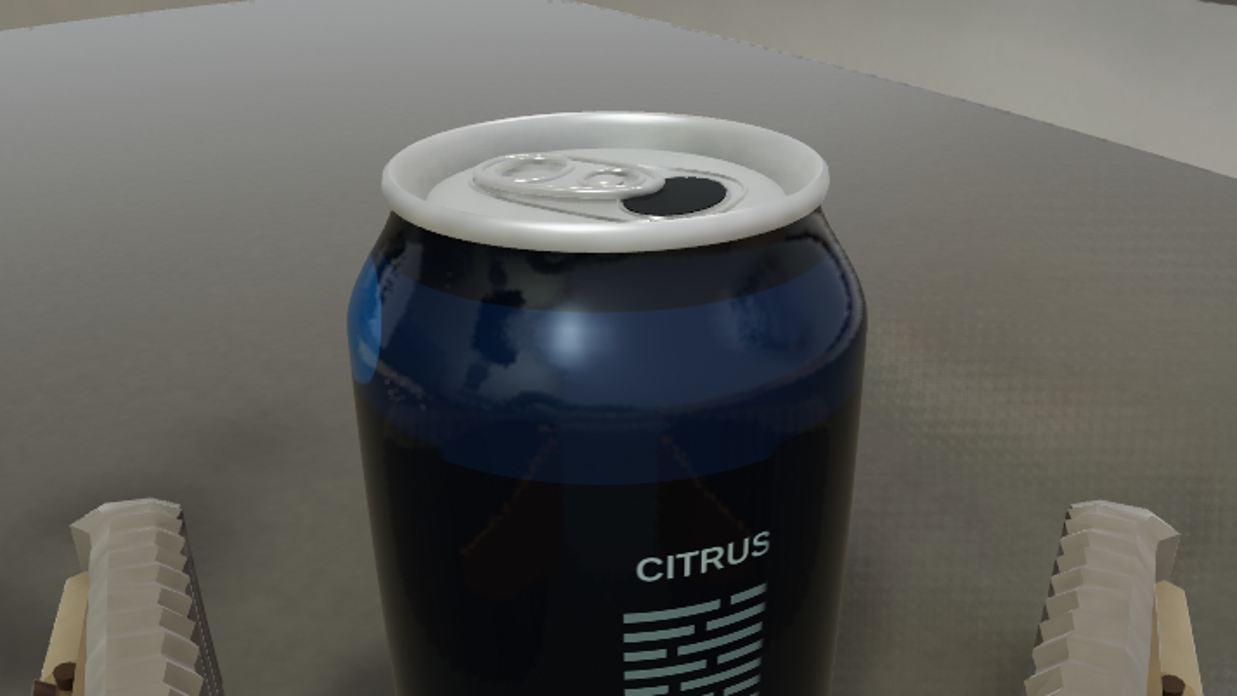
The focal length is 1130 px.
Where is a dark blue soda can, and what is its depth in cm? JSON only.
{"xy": [529, 501], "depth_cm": 11.5}
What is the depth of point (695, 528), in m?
0.117
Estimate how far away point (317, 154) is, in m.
0.637
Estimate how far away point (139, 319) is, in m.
0.399
